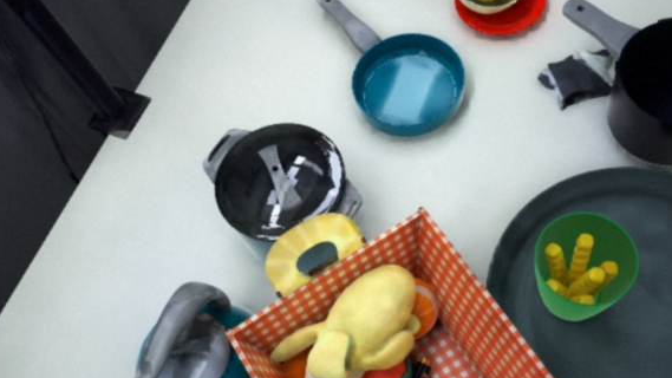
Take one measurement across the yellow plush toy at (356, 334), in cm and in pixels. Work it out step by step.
Real size ≈ 6.3 cm
Edge pixels: (333, 306), (386, 369)
Apparent size = √((386 - 333)² + (369 - 306)²) = 82 px
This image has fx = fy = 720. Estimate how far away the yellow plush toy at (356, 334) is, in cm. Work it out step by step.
Depth = focal length · real size / apparent size = 720 · 6.3 / 82 = 55.3 cm
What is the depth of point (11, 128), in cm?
122.9
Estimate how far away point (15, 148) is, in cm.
124.8
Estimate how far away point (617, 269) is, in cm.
57.3
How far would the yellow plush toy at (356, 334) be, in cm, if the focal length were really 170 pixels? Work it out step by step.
Depth = focal length · real size / apparent size = 170 · 6.3 / 82 = 13.1 cm
